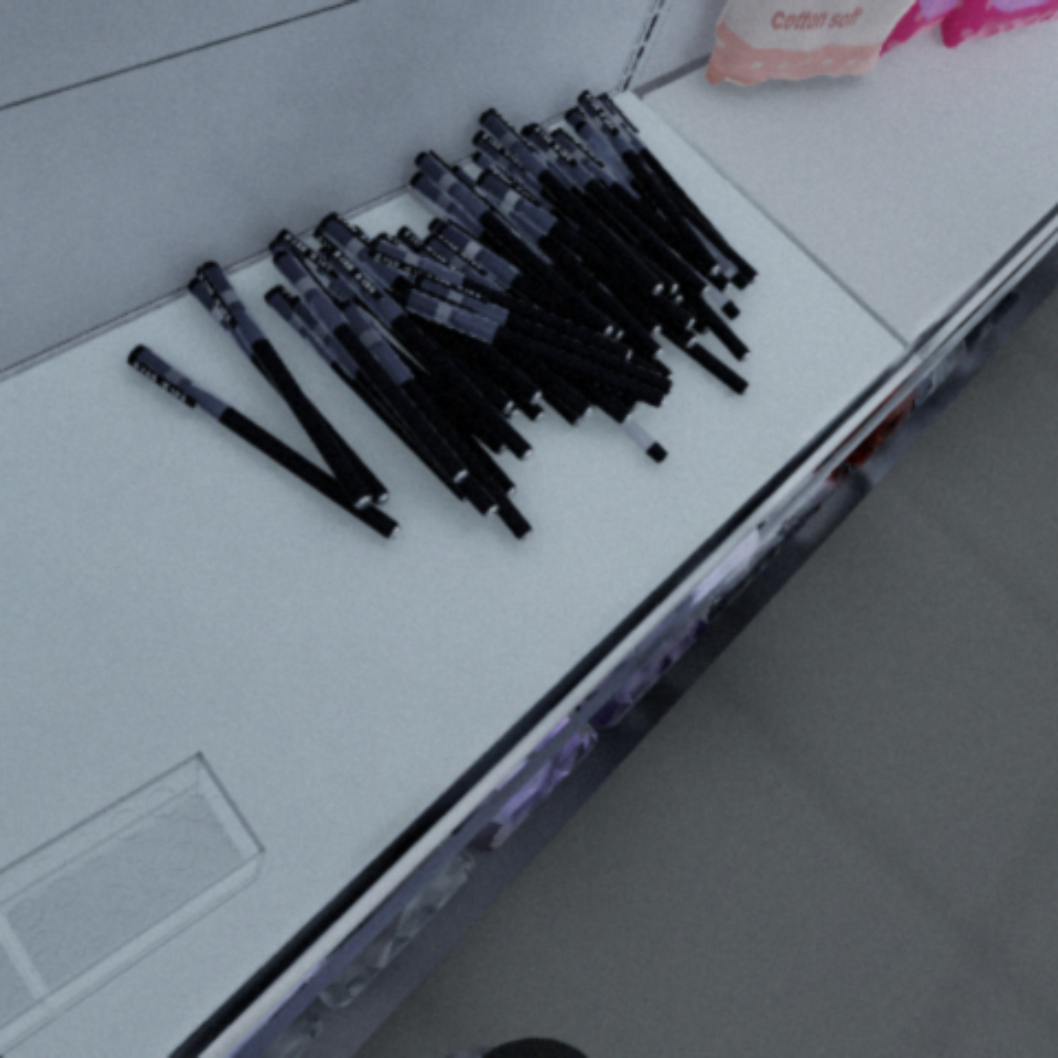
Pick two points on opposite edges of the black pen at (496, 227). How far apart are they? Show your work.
True size ≈ 15.1 cm
Endpoints: (419, 152), (607, 337)
Size in the image = sqrt((607 - 419)^2 + (337 - 152)^2) = 264 px
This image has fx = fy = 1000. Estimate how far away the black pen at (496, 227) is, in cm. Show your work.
Distance = focal length * true size / size in the image = 1000 * 15.1 / 264 = 57.2 cm
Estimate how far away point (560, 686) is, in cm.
47.9
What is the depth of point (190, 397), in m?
0.464
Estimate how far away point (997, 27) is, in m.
0.921
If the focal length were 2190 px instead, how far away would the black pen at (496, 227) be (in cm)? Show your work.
Distance = focal length * true size / size in the image = 2190 * 15.1 / 264 = 125.3 cm
